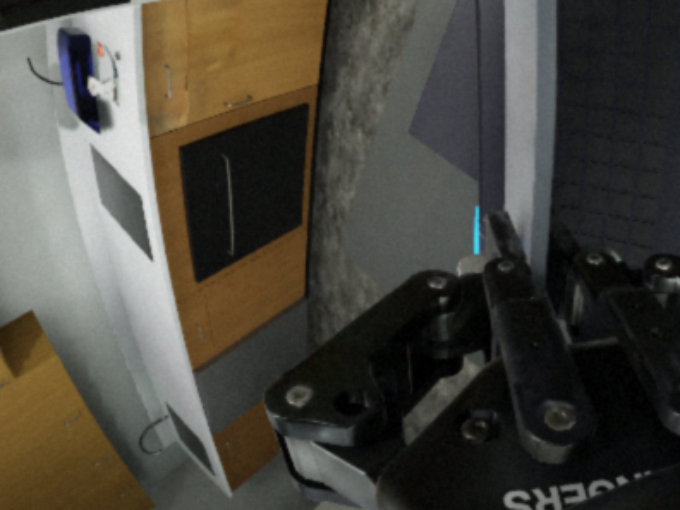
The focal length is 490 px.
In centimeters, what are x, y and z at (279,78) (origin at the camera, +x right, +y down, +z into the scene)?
(-23.6, -63.5, 171.1)

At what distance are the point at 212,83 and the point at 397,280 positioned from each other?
1107 mm

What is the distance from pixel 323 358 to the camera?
0.325ft

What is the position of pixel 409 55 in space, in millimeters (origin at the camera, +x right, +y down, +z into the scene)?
(76, -228, 529)

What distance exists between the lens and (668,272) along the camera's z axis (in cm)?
10.5

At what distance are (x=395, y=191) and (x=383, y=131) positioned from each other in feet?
0.268

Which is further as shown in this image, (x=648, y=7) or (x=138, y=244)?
(x=138, y=244)

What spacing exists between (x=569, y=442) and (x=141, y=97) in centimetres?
148.7

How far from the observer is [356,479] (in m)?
0.082

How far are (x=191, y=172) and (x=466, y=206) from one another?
1.254 m

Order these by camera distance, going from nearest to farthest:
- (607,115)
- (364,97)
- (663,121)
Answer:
(663,121)
(607,115)
(364,97)

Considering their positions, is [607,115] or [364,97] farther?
[364,97]

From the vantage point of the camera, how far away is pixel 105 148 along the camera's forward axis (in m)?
1.698

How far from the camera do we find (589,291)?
106mm

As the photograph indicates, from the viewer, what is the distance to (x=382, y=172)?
2.103 ft

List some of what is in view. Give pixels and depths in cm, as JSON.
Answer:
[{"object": "kitchen drawer", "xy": [165, 98], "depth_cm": 140.6}]

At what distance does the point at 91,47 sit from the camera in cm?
145.6

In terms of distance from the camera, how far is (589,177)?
304 millimetres
